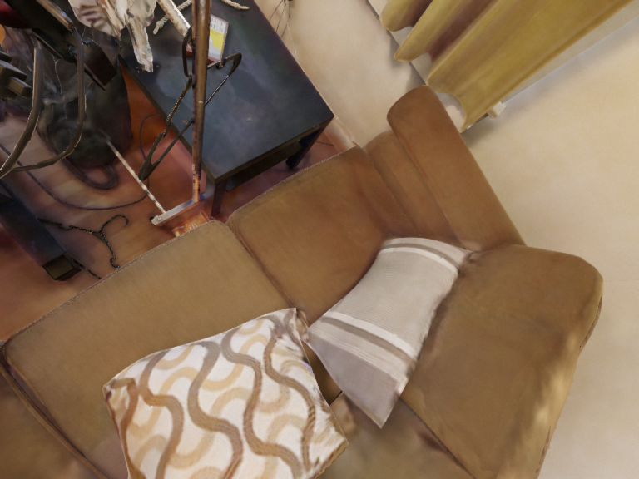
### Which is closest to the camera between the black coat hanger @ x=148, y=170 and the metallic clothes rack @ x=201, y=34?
The metallic clothes rack.

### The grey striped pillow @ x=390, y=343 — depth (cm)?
66.9 cm.

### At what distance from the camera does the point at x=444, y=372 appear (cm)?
68.2 cm.

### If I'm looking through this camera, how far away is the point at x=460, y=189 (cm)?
92.4 cm.

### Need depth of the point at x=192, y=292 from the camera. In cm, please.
72.5 cm.

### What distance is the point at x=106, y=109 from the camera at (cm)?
90.7 cm.

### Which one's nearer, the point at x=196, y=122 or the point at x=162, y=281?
The point at x=196, y=122.

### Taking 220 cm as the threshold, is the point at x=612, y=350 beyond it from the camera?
No.

